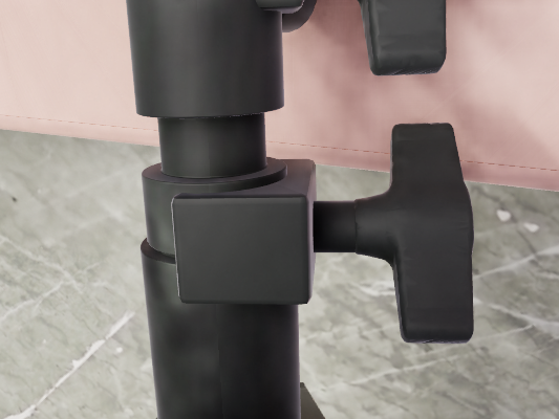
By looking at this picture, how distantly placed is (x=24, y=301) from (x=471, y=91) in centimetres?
24.6

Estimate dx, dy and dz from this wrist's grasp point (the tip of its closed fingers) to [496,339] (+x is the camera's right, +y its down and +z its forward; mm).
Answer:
(94, 15, 110)

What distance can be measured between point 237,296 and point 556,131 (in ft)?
0.221

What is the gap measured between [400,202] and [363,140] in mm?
42

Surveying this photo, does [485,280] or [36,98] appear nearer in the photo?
[36,98]

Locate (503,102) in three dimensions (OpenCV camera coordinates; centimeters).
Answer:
(4.1, -2.0, 11.7)

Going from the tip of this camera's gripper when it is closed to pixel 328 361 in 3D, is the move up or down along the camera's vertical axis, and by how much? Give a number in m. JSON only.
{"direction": "down", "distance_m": 0.028}

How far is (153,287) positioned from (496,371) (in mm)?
198

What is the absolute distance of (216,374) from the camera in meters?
0.092

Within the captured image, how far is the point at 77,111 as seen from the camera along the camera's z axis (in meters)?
0.159

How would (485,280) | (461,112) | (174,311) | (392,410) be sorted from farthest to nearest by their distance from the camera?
(392,410), (485,280), (461,112), (174,311)

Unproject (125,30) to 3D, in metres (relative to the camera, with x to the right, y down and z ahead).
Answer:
(-0.036, -0.041, 0.145)

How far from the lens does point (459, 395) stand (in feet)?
0.845

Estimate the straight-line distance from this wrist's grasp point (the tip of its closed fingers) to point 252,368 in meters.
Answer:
0.049

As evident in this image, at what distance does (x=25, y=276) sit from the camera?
0.293 meters

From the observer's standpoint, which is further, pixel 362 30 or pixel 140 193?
pixel 140 193

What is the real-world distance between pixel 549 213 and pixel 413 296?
169 mm

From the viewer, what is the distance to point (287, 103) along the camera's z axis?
134 mm

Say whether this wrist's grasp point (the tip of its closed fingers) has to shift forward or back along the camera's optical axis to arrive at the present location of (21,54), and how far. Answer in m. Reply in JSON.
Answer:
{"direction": "forward", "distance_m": 0.021}

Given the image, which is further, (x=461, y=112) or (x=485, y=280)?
(x=485, y=280)

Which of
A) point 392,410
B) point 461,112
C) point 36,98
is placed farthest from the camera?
point 392,410

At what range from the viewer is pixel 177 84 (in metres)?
0.082

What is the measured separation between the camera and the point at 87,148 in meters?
0.272

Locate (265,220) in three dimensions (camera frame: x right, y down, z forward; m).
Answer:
(-0.002, 0.001, 0.084)

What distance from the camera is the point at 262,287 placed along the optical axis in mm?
87

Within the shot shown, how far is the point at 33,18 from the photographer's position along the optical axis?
15.4cm

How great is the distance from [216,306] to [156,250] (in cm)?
1.3
